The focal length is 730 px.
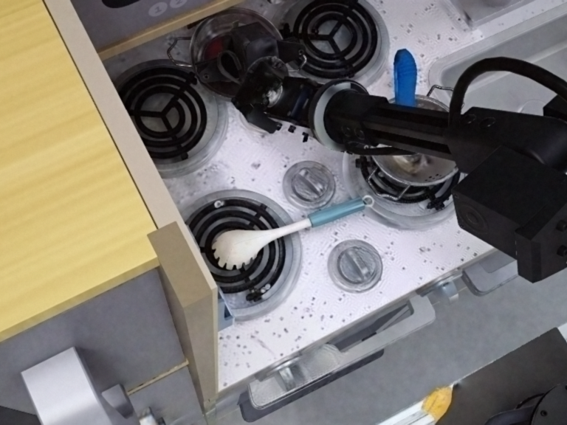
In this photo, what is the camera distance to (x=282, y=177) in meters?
0.749

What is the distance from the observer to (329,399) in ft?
4.179

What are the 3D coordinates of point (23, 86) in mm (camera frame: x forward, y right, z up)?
(267, -97, 47)

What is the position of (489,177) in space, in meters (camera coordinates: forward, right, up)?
(0.342, 0.095, 0.016)

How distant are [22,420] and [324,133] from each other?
26.3cm

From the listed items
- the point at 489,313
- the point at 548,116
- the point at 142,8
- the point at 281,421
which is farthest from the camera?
the point at 489,313

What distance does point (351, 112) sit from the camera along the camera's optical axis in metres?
0.475

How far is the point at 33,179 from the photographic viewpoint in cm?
25.5

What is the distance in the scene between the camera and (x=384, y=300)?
2.349ft

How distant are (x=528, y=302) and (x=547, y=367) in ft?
2.455

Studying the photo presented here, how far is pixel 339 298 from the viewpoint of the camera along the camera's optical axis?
713 mm

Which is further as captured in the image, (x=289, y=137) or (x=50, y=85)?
(x=289, y=137)

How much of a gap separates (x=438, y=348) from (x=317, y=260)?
0.674 meters

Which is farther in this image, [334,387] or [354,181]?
[334,387]

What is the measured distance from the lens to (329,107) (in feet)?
1.628

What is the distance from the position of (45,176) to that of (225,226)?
0.453 m

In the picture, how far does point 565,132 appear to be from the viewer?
35.0 cm
